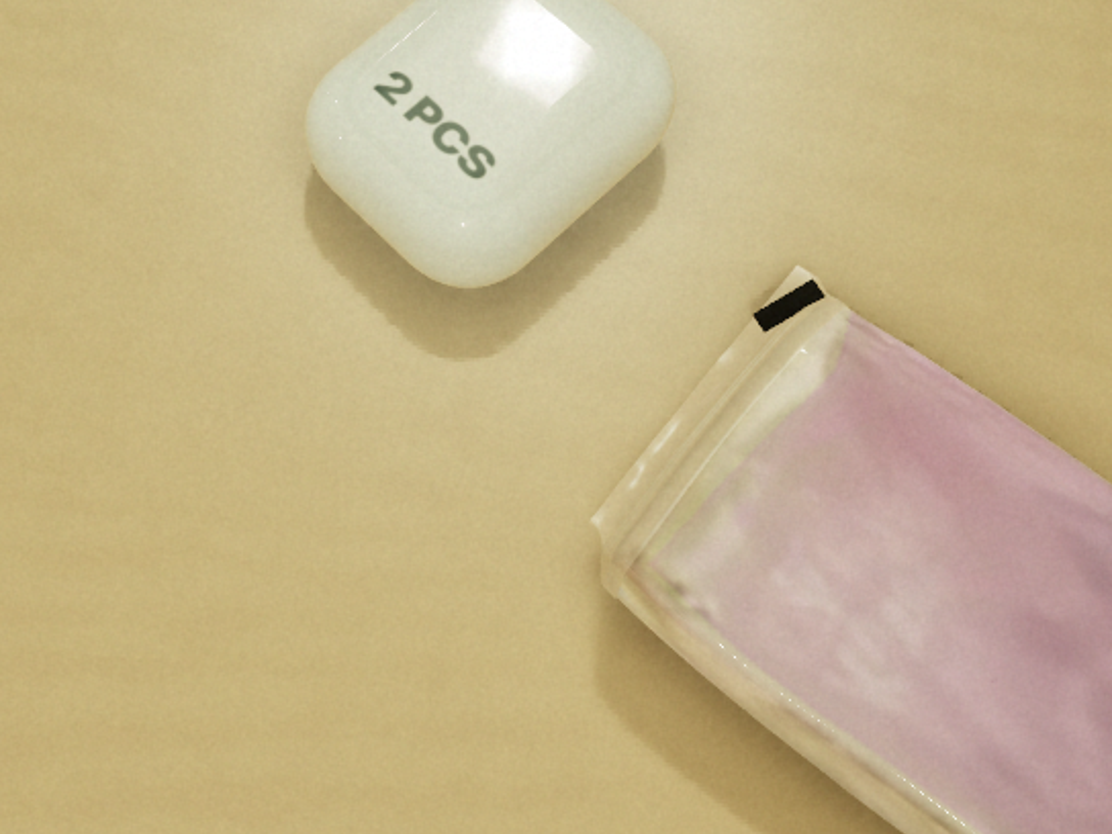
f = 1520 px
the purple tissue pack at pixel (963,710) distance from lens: 19.3 cm
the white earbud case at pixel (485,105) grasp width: 5.2 cm
